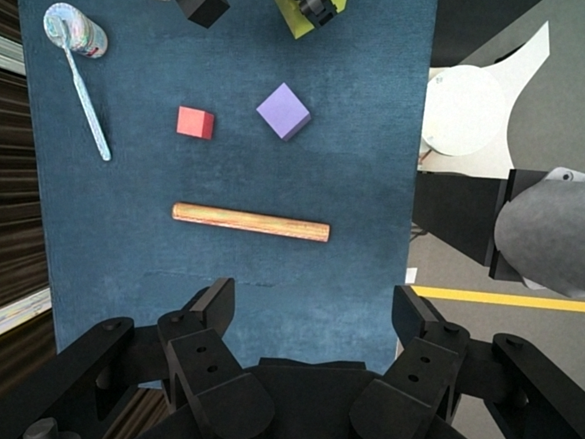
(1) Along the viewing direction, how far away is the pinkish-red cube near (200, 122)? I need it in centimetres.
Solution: roughly 40.6 centimeters
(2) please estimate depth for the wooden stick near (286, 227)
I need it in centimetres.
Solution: roughly 42.9 centimeters
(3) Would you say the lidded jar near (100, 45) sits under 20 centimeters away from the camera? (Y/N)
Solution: N
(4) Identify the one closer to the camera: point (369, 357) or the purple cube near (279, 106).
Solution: the purple cube near (279, 106)
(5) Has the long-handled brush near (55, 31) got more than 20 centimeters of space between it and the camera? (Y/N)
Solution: Y
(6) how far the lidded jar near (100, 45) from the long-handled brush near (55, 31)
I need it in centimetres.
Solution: roughly 5.4 centimeters
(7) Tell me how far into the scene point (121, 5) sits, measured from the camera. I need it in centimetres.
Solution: roughly 42.4 centimeters
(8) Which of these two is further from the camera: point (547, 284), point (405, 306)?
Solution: point (547, 284)
